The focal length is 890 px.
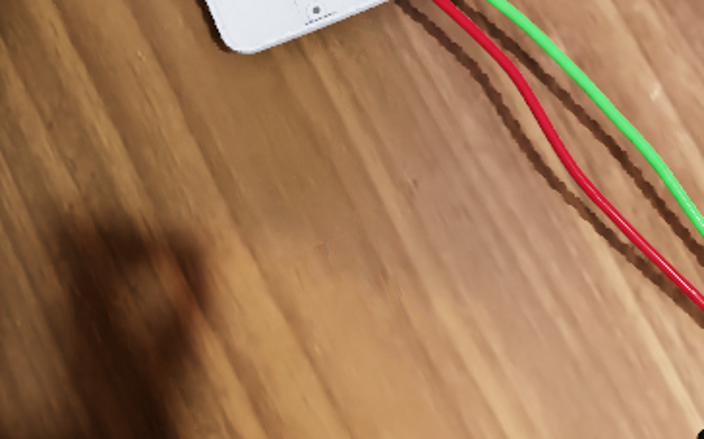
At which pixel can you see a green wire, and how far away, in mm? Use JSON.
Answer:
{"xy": [703, 227], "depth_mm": 261}

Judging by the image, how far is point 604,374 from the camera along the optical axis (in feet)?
0.879

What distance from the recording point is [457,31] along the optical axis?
28.2cm

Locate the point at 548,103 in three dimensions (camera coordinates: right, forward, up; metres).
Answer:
(0.062, 0.279, 0.037)

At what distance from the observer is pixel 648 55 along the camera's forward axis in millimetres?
281

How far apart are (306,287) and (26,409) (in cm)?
9.0

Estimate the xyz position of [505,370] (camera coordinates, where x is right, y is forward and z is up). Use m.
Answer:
(0.046, 0.268, -0.045)

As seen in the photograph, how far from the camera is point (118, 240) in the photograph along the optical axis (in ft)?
0.893

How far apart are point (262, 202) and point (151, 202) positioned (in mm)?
34

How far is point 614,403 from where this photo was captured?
0.267m

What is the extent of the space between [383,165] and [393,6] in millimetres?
52

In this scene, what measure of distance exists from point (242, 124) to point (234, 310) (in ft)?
0.189

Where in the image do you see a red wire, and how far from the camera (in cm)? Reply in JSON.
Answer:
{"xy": [666, 267], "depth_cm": 25.9}

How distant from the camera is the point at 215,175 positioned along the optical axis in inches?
10.83

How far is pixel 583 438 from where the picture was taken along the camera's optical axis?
0.265 m

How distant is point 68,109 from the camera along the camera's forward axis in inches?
10.94
